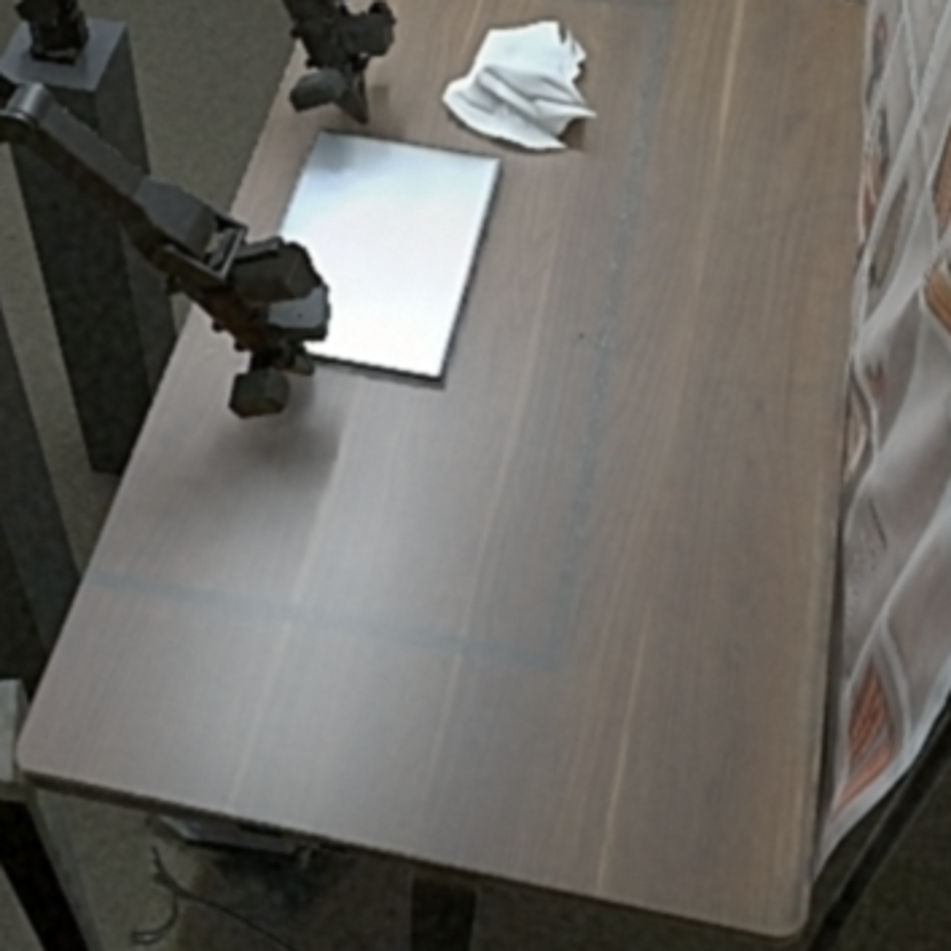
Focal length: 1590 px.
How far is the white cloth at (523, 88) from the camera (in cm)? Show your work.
Actual span ≈ 16.4 cm
Edge pixels: (443, 101), (572, 81)
Apparent span = sqrt((572 - 443)^2 + (101 - 81)^2) = 131 px
Depth = focal length * actual span / apparent span = 1590 * 16.4 / 131 = 199.1 cm
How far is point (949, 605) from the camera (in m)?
1.25
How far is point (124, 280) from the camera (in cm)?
235.0
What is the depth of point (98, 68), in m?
2.08
